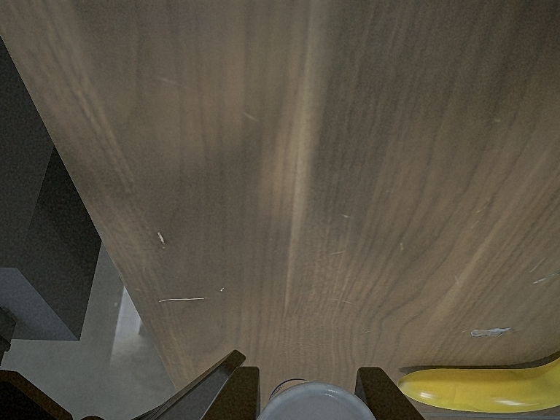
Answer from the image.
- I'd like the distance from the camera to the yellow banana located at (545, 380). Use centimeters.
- ~46.4 centimetres
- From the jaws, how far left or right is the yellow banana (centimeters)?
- 21.0 centimetres to the right
